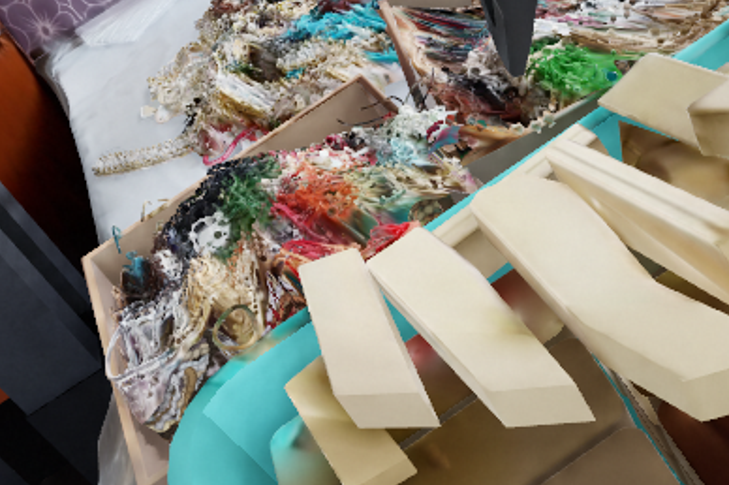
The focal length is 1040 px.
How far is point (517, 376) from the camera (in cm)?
35.7
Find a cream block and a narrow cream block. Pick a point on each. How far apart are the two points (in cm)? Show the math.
Cream block: at (376, 401), depth ≈ 38.6 cm
Narrow cream block: at (465, 328), depth ≈ 38.7 cm
Difference across the image ≈ 4.2 cm
Depth difference = 38.7 - 38.6 = 0.1 cm
Total distance = sqrt(difference across the image^2 + depth difference^2) = sqrt(4.2^2 + 0.1^2) = 4.2 cm
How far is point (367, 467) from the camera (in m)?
0.401
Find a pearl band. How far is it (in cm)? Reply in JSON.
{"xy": [177, 147], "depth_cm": 84.7}
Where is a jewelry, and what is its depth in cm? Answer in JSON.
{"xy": [239, 194], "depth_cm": 56.5}
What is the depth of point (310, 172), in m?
0.558
